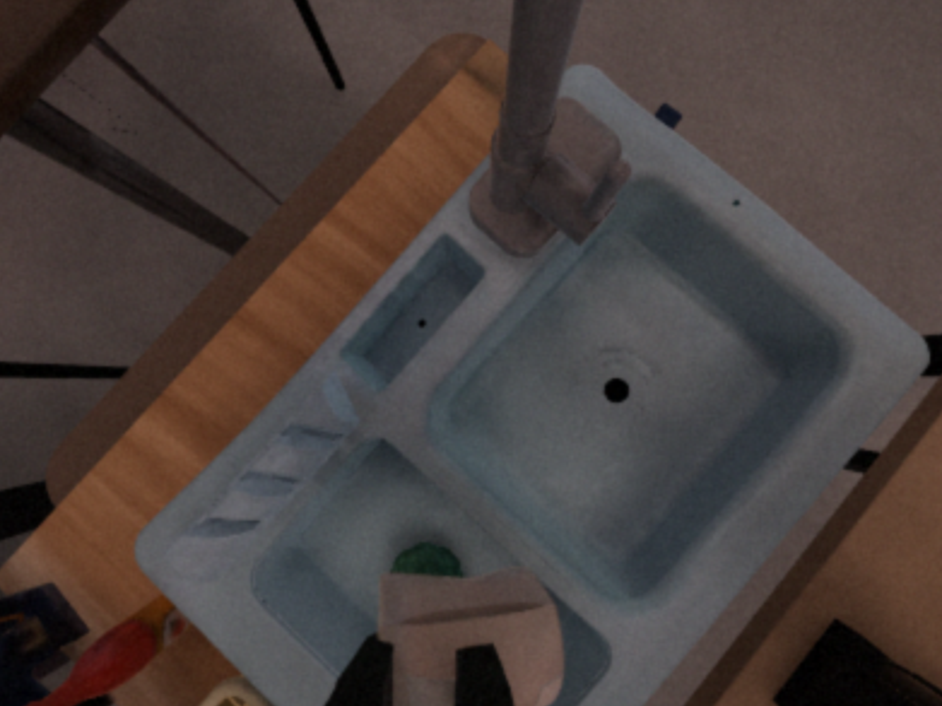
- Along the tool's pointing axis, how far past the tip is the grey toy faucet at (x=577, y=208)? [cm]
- 1.3 cm.
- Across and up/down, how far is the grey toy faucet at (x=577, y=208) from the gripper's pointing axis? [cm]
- 6.1 cm to the right, 18.6 cm up.
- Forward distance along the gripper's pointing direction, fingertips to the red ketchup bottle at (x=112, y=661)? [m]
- 0.079 m.
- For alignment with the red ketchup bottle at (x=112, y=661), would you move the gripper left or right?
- Left.
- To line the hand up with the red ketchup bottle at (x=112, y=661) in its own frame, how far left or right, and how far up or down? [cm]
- 19.6 cm to the left, 5.3 cm down.
